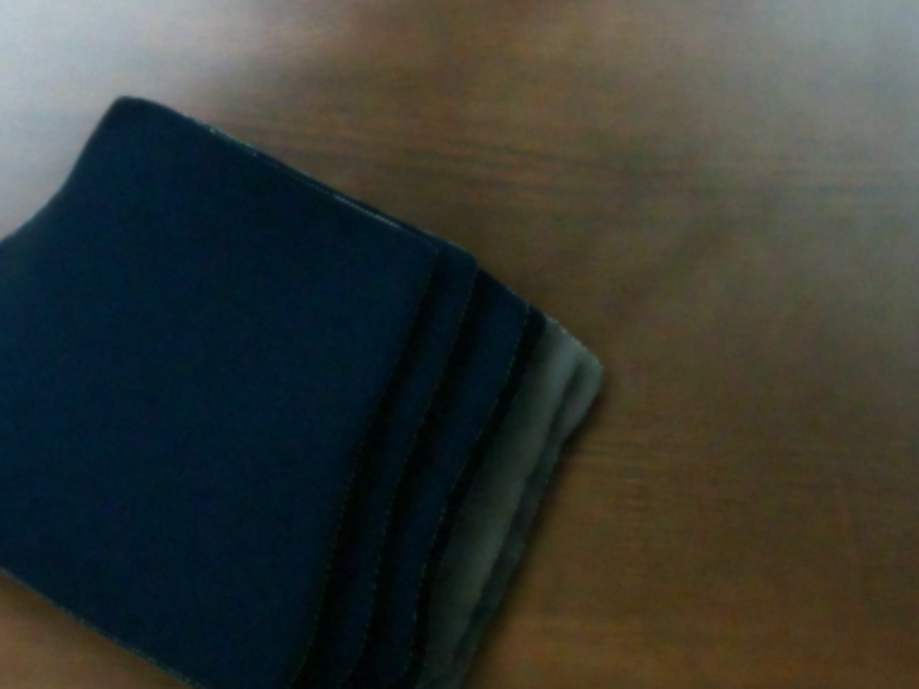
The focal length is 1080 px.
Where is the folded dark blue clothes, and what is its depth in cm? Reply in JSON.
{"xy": [118, 352], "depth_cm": 52.9}
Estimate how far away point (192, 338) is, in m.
0.531
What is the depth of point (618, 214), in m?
0.619
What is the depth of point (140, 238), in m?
0.546
